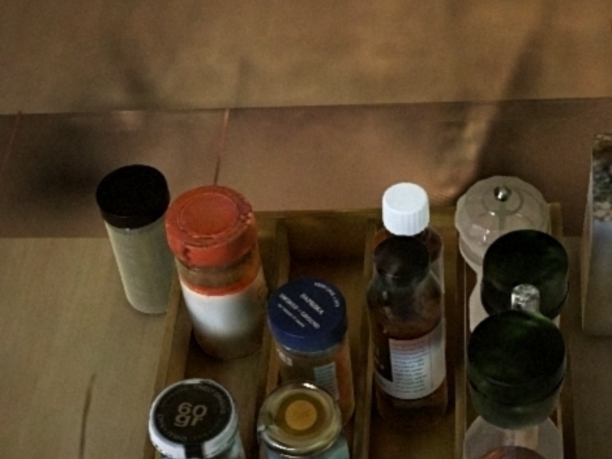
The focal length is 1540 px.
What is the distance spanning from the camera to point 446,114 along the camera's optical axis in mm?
2514

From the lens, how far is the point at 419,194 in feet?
3.056

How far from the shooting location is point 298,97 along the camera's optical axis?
2578 millimetres

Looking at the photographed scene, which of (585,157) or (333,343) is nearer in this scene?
(333,343)

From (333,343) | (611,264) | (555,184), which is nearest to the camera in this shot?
(333,343)

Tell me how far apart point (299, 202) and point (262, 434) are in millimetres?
1513

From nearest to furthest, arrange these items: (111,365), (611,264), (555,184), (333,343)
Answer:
(333,343) < (611,264) < (111,365) < (555,184)

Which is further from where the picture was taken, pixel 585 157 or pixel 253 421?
pixel 585 157

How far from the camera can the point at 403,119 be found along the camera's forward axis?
251.6 cm

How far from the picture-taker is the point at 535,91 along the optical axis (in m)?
2.528

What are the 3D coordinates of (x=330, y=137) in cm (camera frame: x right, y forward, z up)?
(4.0, 250.4, 15.0)

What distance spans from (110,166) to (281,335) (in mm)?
1622

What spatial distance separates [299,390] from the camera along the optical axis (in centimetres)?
92.3

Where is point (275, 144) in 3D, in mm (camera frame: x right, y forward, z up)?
(-49, 2506, 139)

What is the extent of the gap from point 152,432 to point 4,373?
202mm

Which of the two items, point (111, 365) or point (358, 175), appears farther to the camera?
point (358, 175)

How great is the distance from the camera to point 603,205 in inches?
38.04

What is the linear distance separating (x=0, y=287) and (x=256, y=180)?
134.2 cm

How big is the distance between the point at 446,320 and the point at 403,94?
5.038ft

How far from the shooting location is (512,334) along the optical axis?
811 millimetres

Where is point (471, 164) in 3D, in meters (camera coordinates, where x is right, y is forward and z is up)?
(0.263, 2.428, 0.102)

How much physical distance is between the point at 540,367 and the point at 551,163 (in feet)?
5.405

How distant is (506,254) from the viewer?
2.977ft
